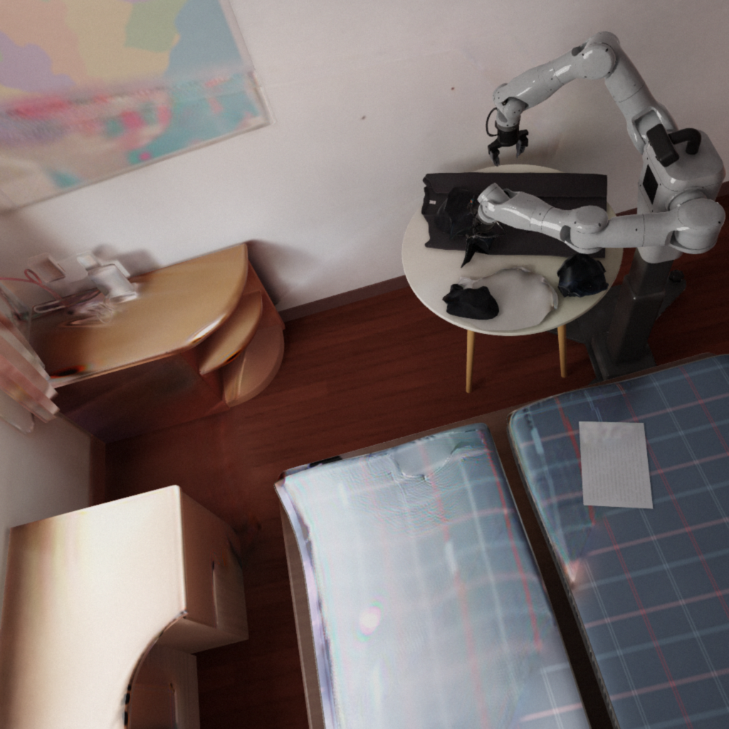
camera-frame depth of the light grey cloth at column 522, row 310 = 2.19 m.
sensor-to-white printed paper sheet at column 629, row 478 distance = 2.05 m.
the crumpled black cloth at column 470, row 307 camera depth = 2.19 m.
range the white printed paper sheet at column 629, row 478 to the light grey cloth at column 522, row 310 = 0.66 m.
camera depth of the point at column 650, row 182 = 1.85 m.
